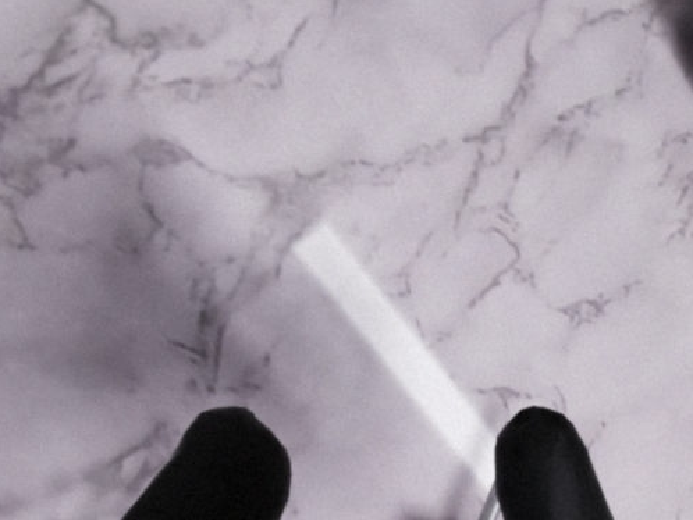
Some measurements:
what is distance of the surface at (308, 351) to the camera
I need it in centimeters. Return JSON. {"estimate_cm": 21.2}
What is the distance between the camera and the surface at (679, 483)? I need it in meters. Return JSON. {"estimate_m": 0.239}
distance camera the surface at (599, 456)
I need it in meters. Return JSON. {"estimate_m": 0.233}
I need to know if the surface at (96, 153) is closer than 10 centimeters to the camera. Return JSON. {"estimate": false}
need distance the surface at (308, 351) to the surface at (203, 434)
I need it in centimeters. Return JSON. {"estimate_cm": 9.4}
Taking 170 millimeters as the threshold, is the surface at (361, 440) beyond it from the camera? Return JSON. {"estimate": true}
